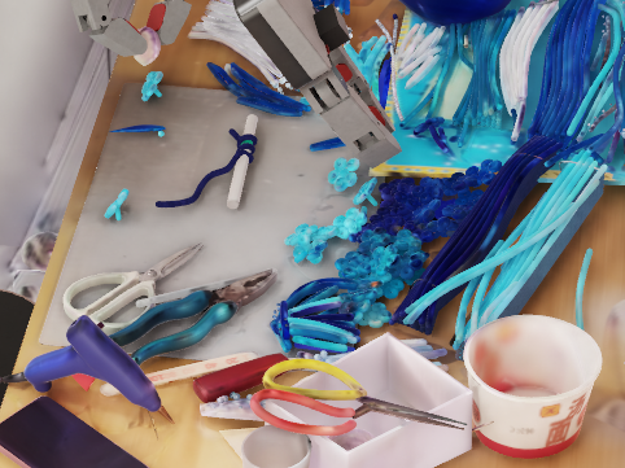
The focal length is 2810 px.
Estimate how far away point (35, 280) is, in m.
3.909
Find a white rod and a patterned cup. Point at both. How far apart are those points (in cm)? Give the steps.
White rod: pixel (234, 188), depth ≈ 285.3 cm
Patterned cup: pixel (538, 389), depth ≈ 259.8 cm
Difference in the image plane ≈ 33.4 cm
Depth difference = 285.3 − 259.8 = 25.5 cm
Straight-line distance = √(difference in the image plane² + depth difference²) = √(33.4² + 25.5²) = 42.0 cm
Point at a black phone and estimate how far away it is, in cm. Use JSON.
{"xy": [33, 433], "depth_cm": 256.7}
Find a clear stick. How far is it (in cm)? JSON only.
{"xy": [240, 278], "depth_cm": 274.4}
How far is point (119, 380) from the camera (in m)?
2.569
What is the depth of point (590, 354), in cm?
253.7
